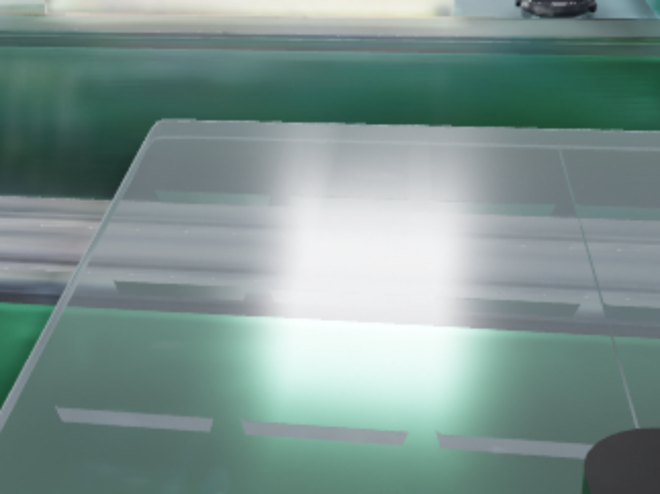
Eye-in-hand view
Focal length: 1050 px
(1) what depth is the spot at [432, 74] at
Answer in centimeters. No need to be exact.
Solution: about 58 cm
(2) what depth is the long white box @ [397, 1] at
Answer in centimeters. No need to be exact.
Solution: about 65 cm
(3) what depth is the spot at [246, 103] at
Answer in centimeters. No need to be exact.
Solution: about 55 cm
